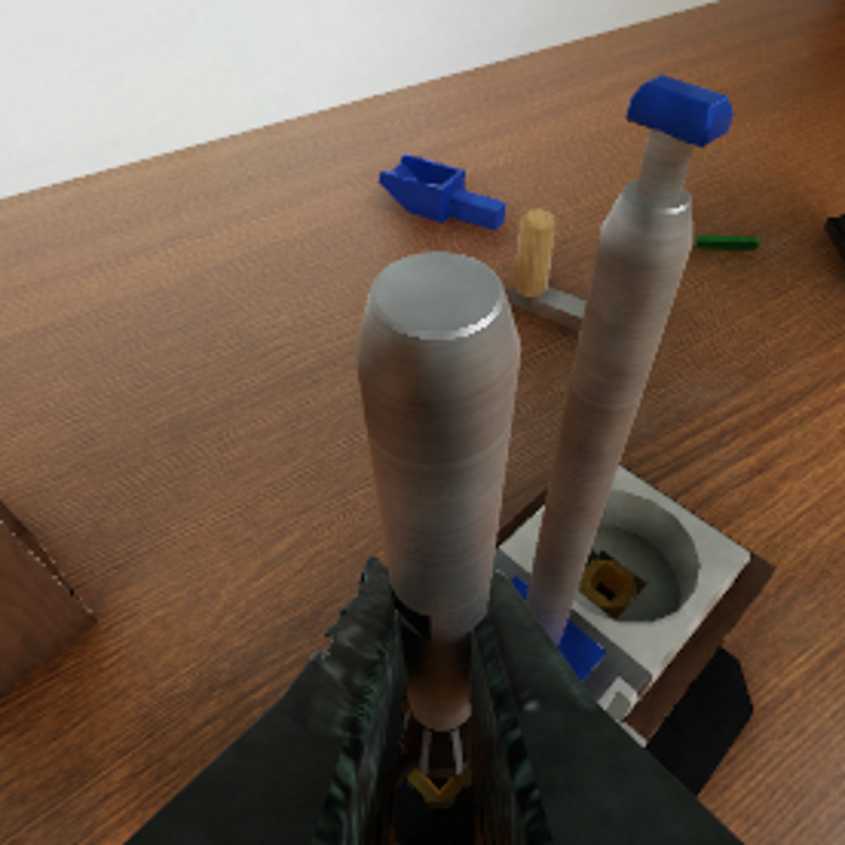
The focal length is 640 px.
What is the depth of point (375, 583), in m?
0.090
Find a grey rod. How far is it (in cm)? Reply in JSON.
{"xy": [460, 362], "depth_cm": 4.1}
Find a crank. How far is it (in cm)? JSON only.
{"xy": [525, 283], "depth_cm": 32.9}
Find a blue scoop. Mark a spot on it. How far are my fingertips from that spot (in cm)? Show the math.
Where the fingertips would meet: at (441, 596), depth ≈ 9.7 cm
Blue scoop: at (439, 200), depth ≈ 38.5 cm
Ahead = object depth - fingertip depth = 38.5 - 9.7 = 28.8 cm
Right of the fingertips ≈ -0.4 cm
Down from the fingertips ≈ -17.4 cm
Straight-line distance = sqrt(ahead^2 + right^2 + down^2) = sqrt(28.8^2 + (-0.4)^2 + (-17.4)^2) = 33.7 cm
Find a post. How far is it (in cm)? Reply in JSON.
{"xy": [607, 402], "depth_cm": 8.4}
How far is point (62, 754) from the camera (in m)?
0.202
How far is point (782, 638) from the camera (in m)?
0.226
